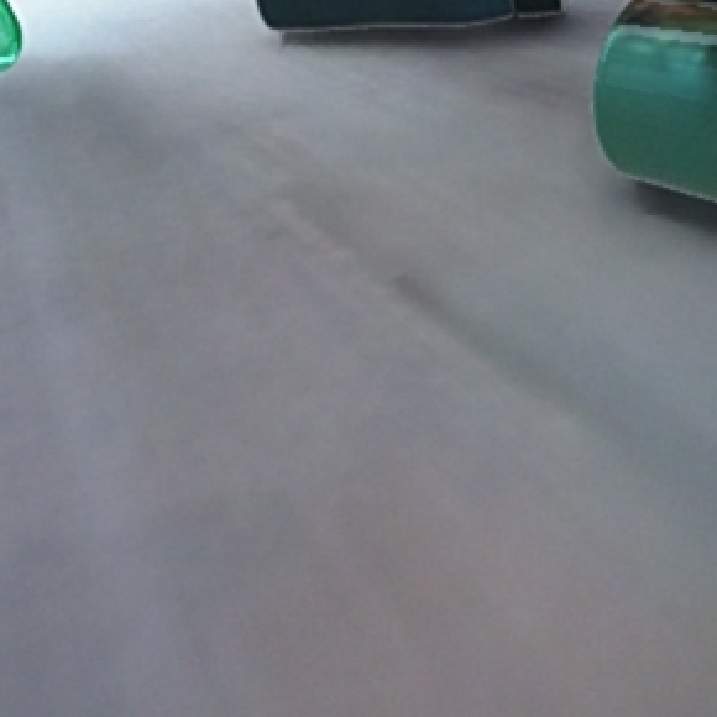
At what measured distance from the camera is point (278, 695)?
0.079 m

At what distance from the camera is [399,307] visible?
0.410 ft

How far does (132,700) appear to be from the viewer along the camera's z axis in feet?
0.274

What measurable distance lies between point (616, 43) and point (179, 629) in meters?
0.115

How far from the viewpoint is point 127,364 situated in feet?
0.423

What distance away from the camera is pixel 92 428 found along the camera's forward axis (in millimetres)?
118

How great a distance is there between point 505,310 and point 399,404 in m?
0.027

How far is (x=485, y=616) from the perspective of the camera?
7.9 cm

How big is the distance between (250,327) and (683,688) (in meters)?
0.088

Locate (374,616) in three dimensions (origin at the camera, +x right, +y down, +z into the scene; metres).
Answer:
(0.003, 0.027, 0.082)

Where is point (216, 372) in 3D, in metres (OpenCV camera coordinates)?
(-0.021, 0.001, 0.122)

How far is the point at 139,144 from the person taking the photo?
0.708ft

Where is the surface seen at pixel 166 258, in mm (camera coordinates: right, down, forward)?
(-37, -23, 156)

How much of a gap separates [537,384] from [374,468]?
0.026m

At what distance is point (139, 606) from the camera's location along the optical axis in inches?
3.61

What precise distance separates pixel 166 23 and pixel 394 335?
30.9 centimetres

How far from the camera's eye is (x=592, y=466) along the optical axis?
0.292 ft

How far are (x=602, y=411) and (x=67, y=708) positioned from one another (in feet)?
0.219
